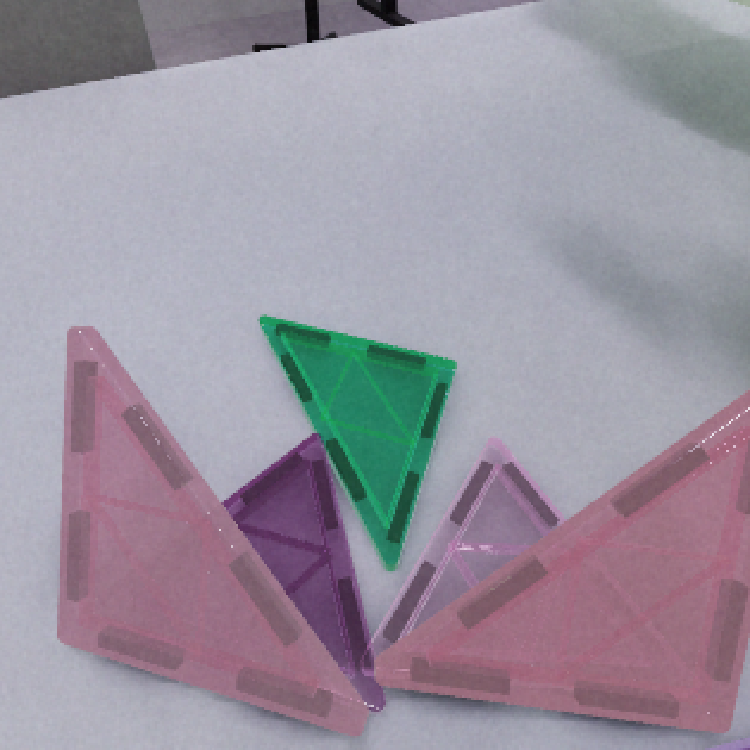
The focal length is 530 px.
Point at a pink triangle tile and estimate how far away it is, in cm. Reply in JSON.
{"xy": [586, 617], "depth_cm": 10.4}
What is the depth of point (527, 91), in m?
0.326
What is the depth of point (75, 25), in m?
0.386
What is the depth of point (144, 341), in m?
0.188
